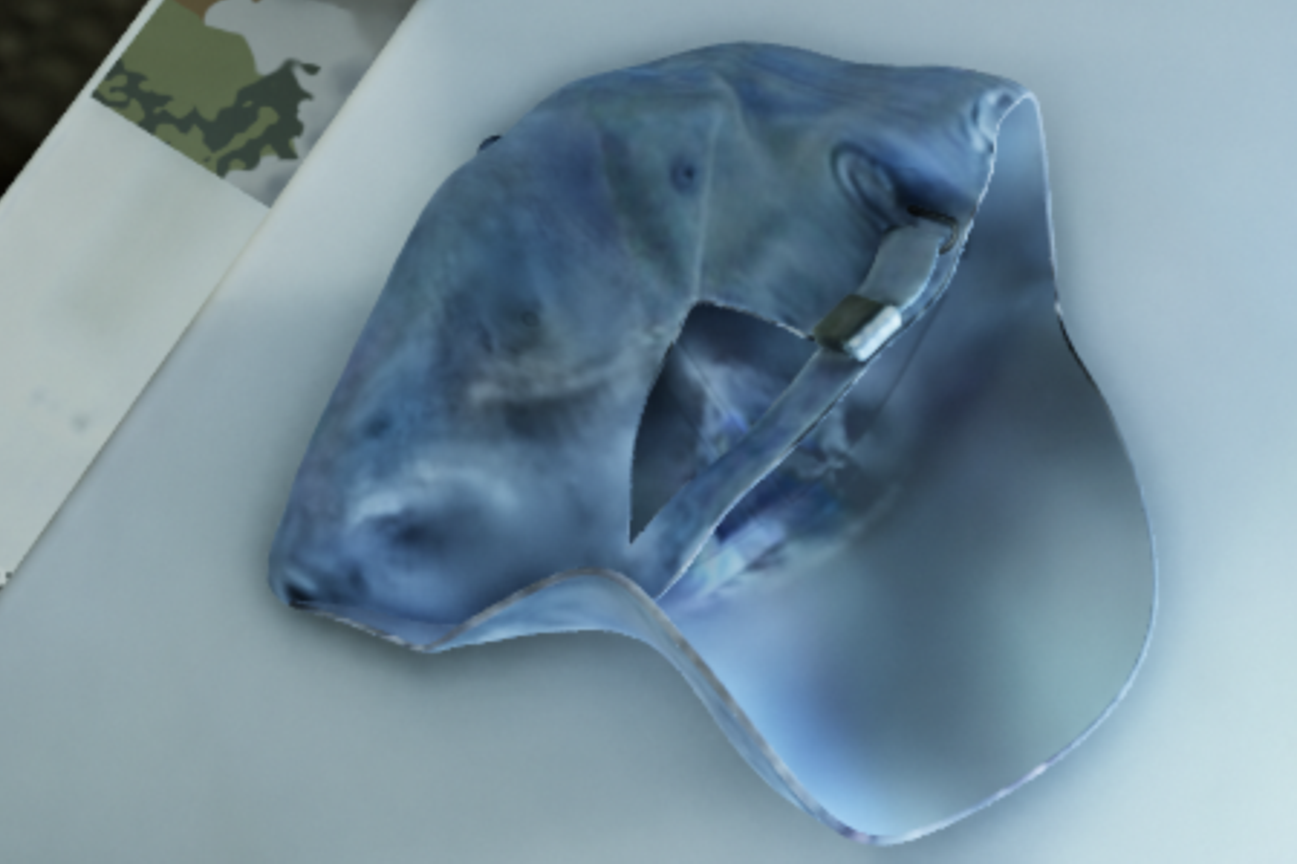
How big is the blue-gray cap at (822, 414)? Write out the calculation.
True span ≈ 21.1 cm
Endpoints: (404, 240), (1154, 553)
Apparent span = √((1154 − 404)² + (553 − 240)²) = 813 px
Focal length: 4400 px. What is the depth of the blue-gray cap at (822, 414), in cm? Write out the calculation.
Distance = focal length × true span / apparent span = 4400 × 21.1 / 813 = 114.2 cm
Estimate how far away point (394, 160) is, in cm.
120.0
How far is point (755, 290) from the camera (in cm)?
115.8
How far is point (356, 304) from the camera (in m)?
1.182
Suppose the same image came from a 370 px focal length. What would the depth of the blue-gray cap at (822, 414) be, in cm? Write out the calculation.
Distance = focal length × true span / apparent span = 370 × 21.1 / 813 = 9.6 cm
